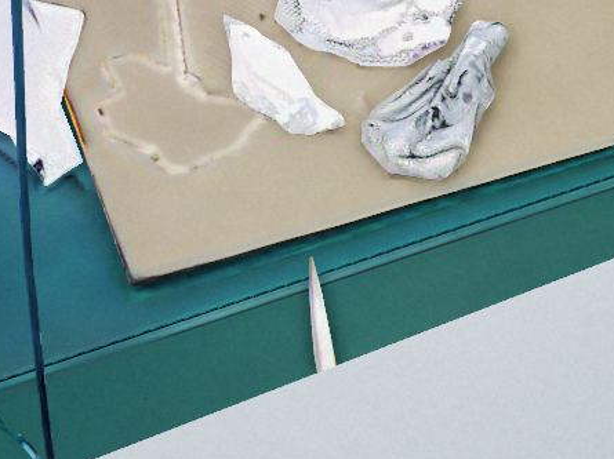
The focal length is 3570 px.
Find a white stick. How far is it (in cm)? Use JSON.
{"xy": [327, 361], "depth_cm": 192.3}
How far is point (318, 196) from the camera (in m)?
1.960
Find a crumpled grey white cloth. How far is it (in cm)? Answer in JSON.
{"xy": [429, 131], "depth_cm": 196.8}
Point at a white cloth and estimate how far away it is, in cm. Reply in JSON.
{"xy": [272, 79], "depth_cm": 198.3}
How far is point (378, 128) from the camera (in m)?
1.967
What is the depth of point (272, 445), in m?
1.315
